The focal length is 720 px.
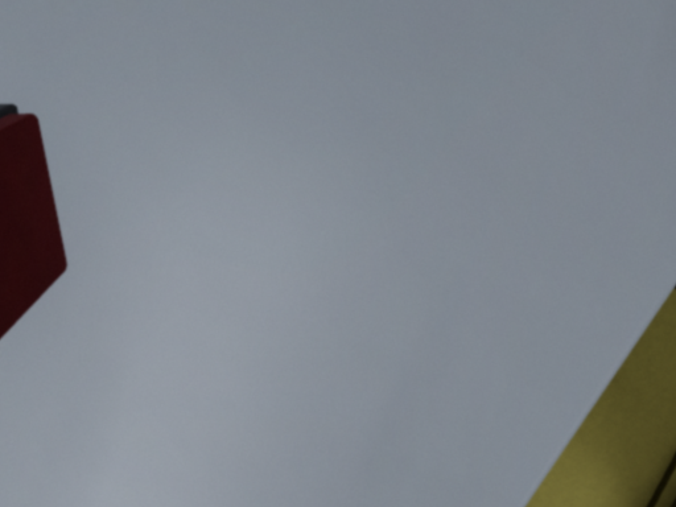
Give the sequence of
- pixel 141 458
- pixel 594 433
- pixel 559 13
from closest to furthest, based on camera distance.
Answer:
pixel 559 13 < pixel 141 458 < pixel 594 433

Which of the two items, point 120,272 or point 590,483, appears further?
point 590,483

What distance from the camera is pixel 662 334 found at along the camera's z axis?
706 millimetres

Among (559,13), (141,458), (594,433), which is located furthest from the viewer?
(594,433)

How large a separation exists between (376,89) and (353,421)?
0.103 metres

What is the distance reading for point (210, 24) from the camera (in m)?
0.179

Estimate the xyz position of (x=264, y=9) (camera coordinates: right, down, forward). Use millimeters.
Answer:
(-18, -60, 177)

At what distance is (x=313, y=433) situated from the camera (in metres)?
0.228

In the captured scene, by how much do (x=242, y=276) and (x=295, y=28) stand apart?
70 millimetres

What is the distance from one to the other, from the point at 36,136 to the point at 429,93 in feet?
0.373

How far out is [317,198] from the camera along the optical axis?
196 millimetres

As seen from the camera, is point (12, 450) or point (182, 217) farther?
point (12, 450)

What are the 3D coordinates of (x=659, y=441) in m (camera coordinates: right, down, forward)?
(0.344, 0.201, 0.757)

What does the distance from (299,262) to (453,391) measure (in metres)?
0.063

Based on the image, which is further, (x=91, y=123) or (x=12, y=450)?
(x=12, y=450)

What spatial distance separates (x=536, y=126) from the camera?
185 mm

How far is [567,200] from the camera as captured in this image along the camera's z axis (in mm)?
193

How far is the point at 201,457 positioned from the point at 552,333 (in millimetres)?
117

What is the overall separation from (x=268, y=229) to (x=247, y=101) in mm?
36

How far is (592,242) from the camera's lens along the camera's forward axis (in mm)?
197

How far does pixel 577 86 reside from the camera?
0.180m

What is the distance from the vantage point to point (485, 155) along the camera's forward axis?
18.9cm

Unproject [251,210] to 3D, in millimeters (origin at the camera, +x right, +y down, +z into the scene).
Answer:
(-24, -12, 198)
